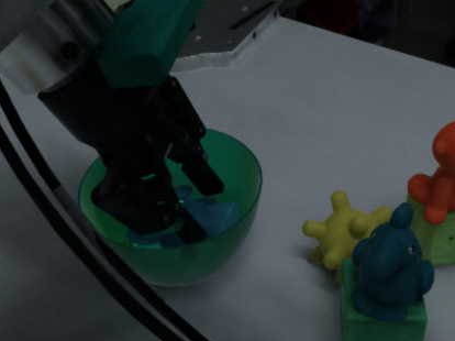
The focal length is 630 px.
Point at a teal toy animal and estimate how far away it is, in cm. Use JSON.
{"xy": [387, 265], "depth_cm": 39.1}
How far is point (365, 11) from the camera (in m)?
1.926
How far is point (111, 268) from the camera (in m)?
0.560
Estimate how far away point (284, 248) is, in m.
0.560
